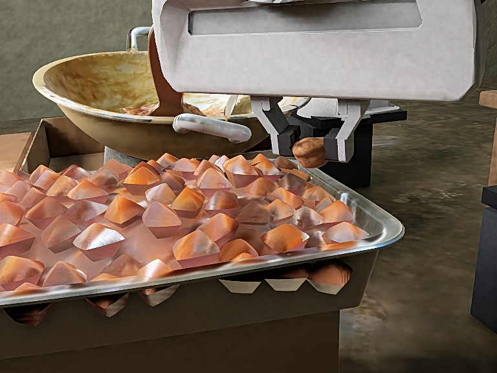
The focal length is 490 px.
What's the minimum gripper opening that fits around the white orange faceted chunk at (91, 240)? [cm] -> roughly 2.3 centimetres
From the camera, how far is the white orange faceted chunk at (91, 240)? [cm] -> The depth is 29.0 centimetres.
